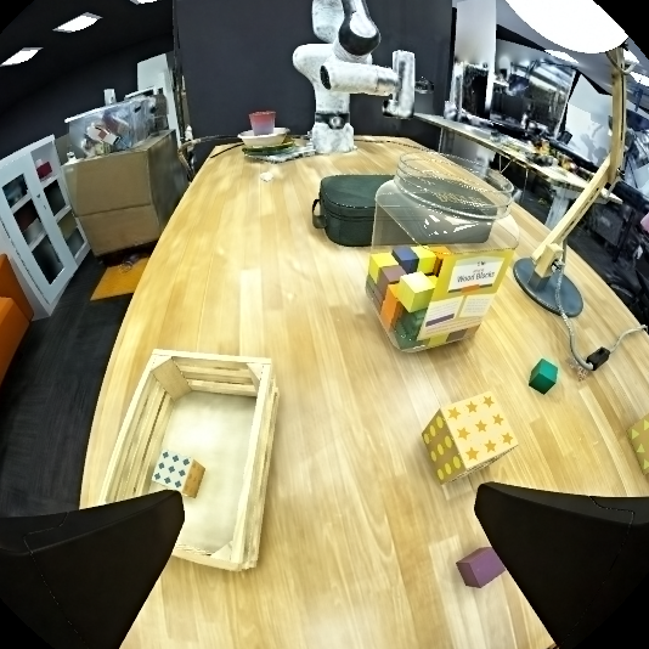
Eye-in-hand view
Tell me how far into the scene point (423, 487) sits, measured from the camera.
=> approx. 210mm
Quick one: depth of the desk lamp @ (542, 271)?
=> approx. 348mm
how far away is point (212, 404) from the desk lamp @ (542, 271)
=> approx. 472mm
